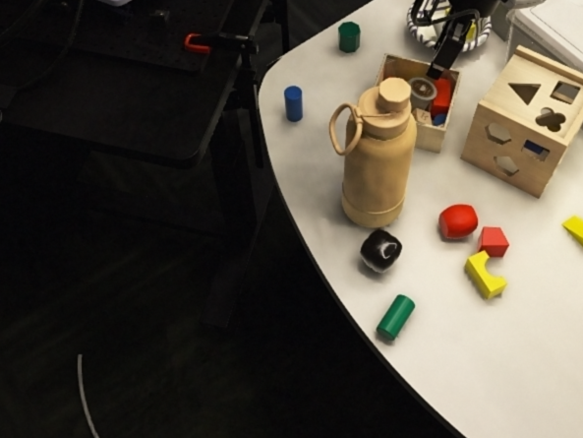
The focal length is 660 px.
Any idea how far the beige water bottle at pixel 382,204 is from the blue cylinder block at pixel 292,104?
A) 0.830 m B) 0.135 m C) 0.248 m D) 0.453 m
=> C)
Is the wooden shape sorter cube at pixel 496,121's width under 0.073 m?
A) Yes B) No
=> B)
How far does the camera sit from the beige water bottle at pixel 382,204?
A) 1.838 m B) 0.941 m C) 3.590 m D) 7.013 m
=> B)
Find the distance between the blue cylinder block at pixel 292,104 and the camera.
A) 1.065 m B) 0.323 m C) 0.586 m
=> A)
